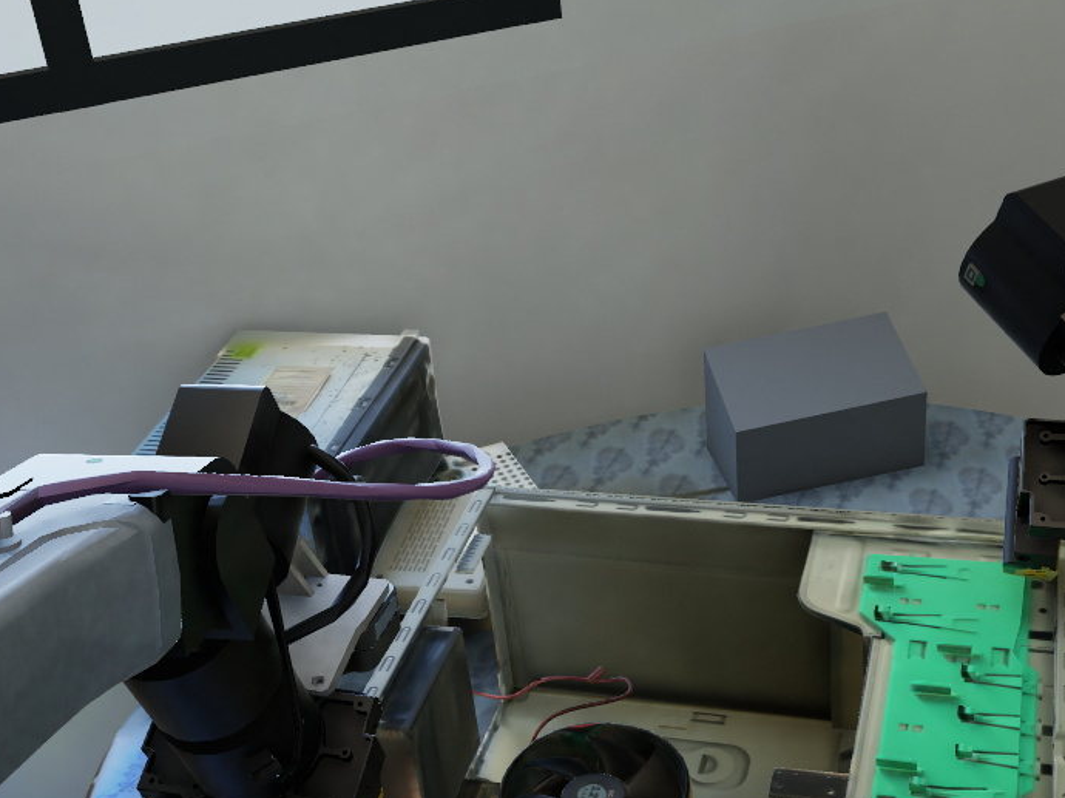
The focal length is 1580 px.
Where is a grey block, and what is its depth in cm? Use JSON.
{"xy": [763, 440], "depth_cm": 118.4}
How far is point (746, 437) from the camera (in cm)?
118.0
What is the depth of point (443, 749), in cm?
83.3
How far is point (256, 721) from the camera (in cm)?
61.8
